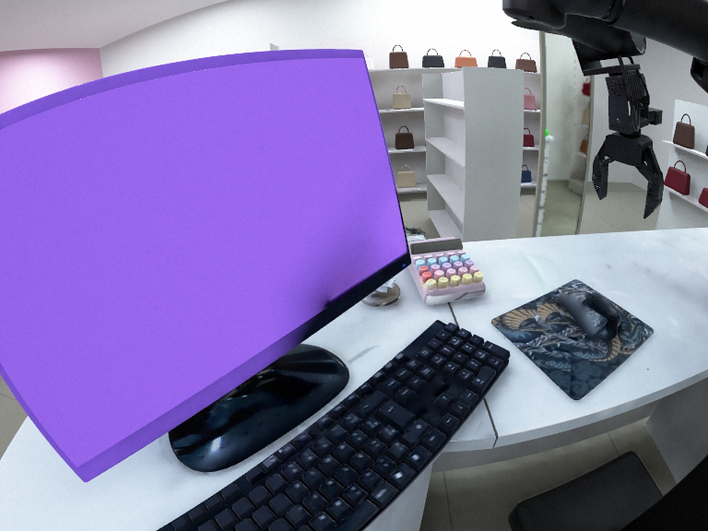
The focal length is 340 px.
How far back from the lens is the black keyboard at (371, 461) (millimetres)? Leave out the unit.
293
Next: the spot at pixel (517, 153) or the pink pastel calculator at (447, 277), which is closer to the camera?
pink pastel calculator at (447, 277)
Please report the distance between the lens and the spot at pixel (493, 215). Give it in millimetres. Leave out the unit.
2157
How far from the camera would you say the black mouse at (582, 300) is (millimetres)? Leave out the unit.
440
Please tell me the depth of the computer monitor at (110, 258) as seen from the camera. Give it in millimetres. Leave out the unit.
205
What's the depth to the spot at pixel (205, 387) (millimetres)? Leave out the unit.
267
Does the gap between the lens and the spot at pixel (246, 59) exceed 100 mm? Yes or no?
yes
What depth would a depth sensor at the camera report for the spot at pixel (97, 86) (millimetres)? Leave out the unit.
178
